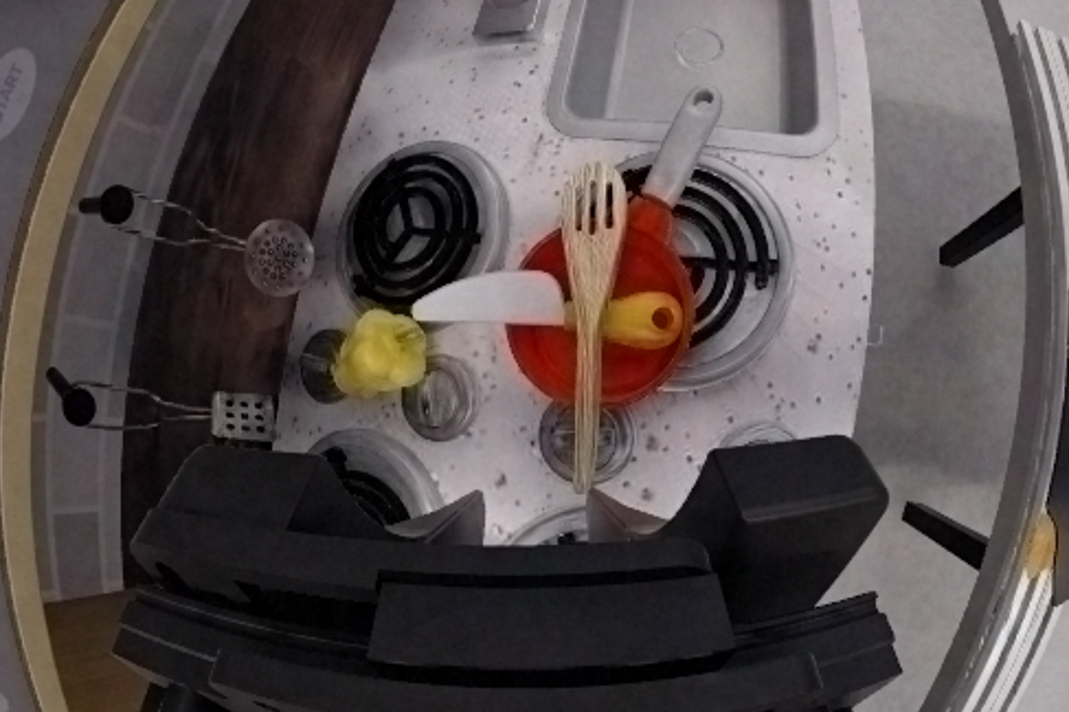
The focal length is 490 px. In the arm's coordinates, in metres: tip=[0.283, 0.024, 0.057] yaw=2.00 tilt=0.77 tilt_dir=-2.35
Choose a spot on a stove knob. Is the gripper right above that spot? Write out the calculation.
Stove knob: pixel (440, 392)
Going straight down, the gripper lands at: (580, 473)
Error right in the picture ≈ -0.094 m
Error up in the picture ≈ 0.039 m
Picture right, in the arm's axes = (cos(yaw), sin(yaw)) = (cos(2.00), sin(2.00)) = (-0.416, 0.909)
Picture up, in the arm's axes = (-sin(yaw), cos(yaw)) = (-0.909, -0.416)
Move = error right · picture right + error up · picture up = -0.094 · (-0.416, 0.909) + 0.039 · (-0.909, -0.416) = (0.004, -0.102) m
Goal = tip + move = (0.283, 0.024) + (0.004, -0.102) = (0.287, -0.078) m
Distance to move = √(0.004² + (-0.102)²) = 0.102 m
Lined up (within 0.02 m)? 0.102 ≥ 0.02, so no
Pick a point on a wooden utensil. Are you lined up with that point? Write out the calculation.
Wooden utensil: pixel (584, 251)
Going straight down, the gripper lands at: (580, 473)
Error right in the picture ≈ 0.005 m
Error up in the picture ≈ 0.101 m
Picture right, in the arm's axes = (cos(yaw), sin(yaw)) = (cos(2.00), sin(2.00)) = (-0.416, 0.909)
Picture up, in the arm's axes = (-sin(yaw), cos(yaw)) = (-0.909, -0.416)
Move = error right · picture right + error up · picture up = 0.005 · (-0.416, 0.909) + 0.101 · (-0.909, -0.416) = (-0.094, -0.037) m
Goal = tip + move = (0.283, 0.024) + (-0.094, -0.037) = (0.189, -0.013) m
Distance to move = √((-0.094)² + (-0.037)²) = 0.101 m
Lined up (within 0.02 m)? 0.101 ≥ 0.02, so no
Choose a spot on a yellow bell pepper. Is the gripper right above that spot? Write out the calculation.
Yellow bell pepper: pixel (389, 343)
Going straight down, the gripper lands at: (580, 473)
Error right in the picture ≈ -0.108 m
Error up in the picture ≈ 0.066 m
Picture right, in the arm's axes = (cos(yaw), sin(yaw)) = (cos(2.00), sin(2.00)) = (-0.416, 0.909)
Picture up, in the arm's axes = (-sin(yaw), cos(yaw)) = (-0.909, -0.416)
Move = error right · picture right + error up · picture up = -0.108 · (-0.416, 0.909) + 0.066 · (-0.909, -0.416) = (-0.015, -0.126) m
Goal = tip + move = (0.283, 0.024) + (-0.015, -0.126) = (0.268, -0.102) m
Distance to move = √((-0.015)² + (-0.126)²) = 0.127 m
Lined up (within 0.02 m)? 0.127 ≥ 0.02, so no
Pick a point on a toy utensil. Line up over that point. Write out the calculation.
Toy utensil: pixel (477, 291)
Going straight down, the gripper lands at: (580, 473)
Error right in the picture ≈ -0.048 m
Error up in the picture ≈ 0.087 m
Picture right, in the arm's axes = (cos(yaw), sin(yaw)) = (cos(2.00), sin(2.00)) = (-0.416, 0.909)
Picture up, in the arm's axes = (-sin(yaw), cos(yaw)) = (-0.909, -0.416)
Move = error right · picture right + error up · picture up = -0.048 · (-0.416, 0.909) + 0.087 · (-0.909, -0.416) = (-0.059, -0.080) m
Goal = tip + move = (0.283, 0.024) + (-0.059, -0.080) = (0.224, -0.056) m
Distance to move = √((-0.059)² + (-0.080)²) = 0.099 m
Lined up before moving (within 0.02 m)? 0.099 ≥ 0.02, so no
